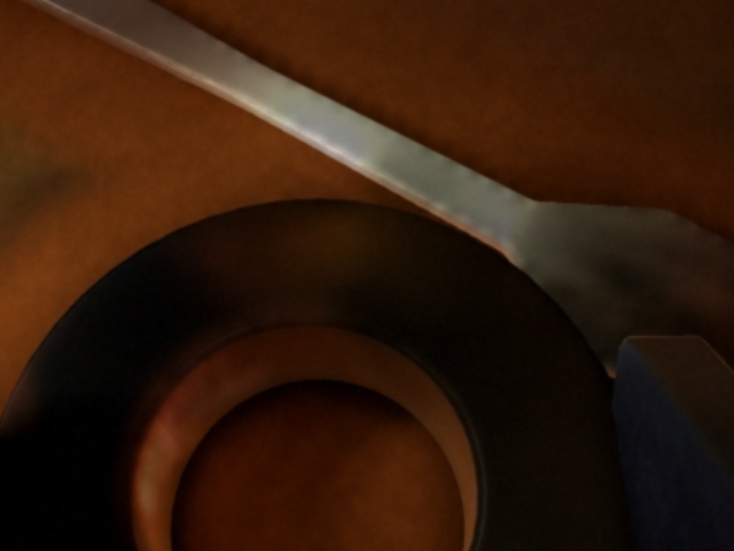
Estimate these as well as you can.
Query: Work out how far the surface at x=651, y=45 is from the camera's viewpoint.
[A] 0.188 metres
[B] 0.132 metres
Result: B
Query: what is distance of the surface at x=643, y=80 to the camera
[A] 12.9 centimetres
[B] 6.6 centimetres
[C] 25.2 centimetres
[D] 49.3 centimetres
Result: A
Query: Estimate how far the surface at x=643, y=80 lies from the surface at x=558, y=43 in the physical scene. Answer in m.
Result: 0.014 metres.
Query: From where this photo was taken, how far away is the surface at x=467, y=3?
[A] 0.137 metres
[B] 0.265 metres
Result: A
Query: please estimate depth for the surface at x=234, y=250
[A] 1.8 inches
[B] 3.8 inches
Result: B
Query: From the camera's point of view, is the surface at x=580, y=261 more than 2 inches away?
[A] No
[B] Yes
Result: B
